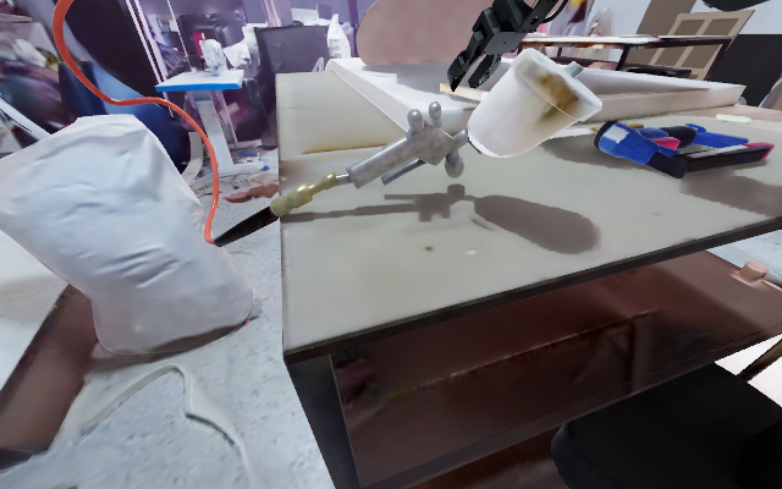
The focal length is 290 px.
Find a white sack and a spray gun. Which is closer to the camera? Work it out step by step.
White sack: at (87, 215), depth ≈ 88.5 cm
Spray gun: at (534, 117), depth ≈ 26.7 cm
Depths: 26.7 < 88.5
Closer: spray gun
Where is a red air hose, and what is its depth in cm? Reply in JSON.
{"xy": [58, 33], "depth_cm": 32.2}
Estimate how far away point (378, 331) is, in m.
0.22
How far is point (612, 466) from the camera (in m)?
0.68
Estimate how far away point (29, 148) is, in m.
0.83
